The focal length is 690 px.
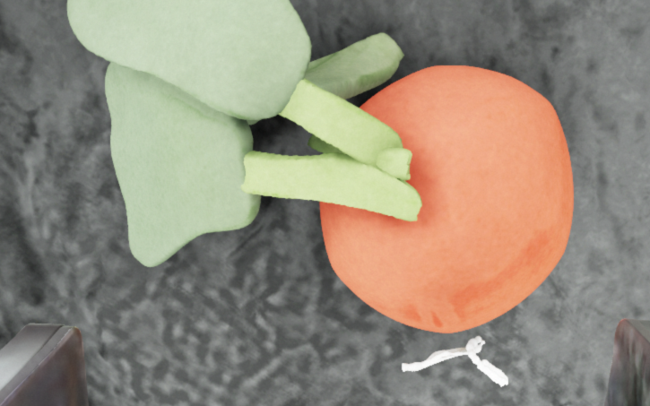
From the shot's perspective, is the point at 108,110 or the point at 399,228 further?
the point at 108,110

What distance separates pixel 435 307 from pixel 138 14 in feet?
0.372

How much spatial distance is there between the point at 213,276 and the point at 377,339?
0.219 ft

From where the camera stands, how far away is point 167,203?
0.690 ft

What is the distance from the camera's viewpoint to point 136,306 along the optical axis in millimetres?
258

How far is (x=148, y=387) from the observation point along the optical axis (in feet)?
0.873

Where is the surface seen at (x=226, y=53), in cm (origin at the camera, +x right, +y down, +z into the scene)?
(-2.4, -3.6, 16.4)

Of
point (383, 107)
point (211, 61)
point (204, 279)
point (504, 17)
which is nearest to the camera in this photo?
point (211, 61)

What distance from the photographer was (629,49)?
234 millimetres

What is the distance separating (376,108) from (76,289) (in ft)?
0.447

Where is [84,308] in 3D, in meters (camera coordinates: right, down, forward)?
(-0.090, 0.040, 0.258)

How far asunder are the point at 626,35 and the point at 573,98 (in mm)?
27

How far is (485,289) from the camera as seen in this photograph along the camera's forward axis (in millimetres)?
187

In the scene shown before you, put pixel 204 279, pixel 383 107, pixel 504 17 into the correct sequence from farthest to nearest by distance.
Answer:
pixel 204 279 → pixel 504 17 → pixel 383 107

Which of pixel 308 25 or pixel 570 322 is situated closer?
pixel 308 25

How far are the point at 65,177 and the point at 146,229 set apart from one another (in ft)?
0.137

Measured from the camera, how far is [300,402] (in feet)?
0.883

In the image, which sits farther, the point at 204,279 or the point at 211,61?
the point at 204,279

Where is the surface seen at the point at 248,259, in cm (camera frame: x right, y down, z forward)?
(-2.8, 2.1, 25.4)

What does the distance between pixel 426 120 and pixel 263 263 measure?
98 mm

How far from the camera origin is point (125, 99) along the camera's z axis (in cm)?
21.6

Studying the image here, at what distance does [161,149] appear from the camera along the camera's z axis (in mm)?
202

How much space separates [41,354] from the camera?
98mm
